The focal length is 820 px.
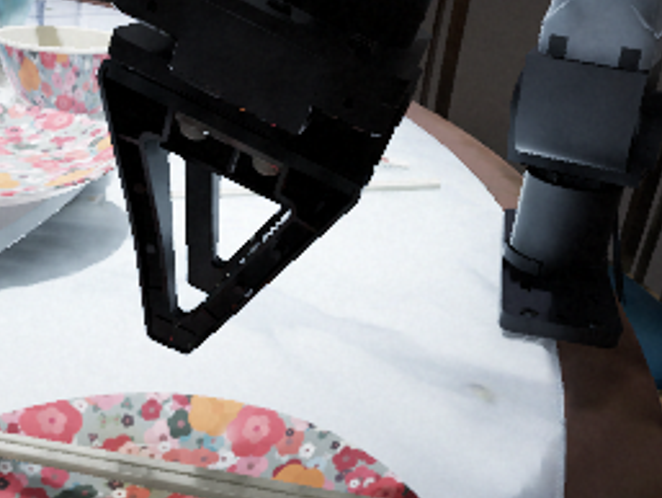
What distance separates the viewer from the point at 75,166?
1.819 feet

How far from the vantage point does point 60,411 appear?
12.86 inches

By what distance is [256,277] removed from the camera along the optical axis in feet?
0.75

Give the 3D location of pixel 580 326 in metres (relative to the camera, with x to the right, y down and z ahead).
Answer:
(0.142, 0.045, 0.464)

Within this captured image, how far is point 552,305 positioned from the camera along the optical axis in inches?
19.15

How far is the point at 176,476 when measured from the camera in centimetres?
28.5

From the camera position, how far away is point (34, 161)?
0.56 metres

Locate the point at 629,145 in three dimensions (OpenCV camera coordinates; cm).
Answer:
(16.6, -5.5, 46.5)

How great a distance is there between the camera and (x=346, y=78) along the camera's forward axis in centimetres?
17.5

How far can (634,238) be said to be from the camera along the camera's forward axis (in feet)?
4.50
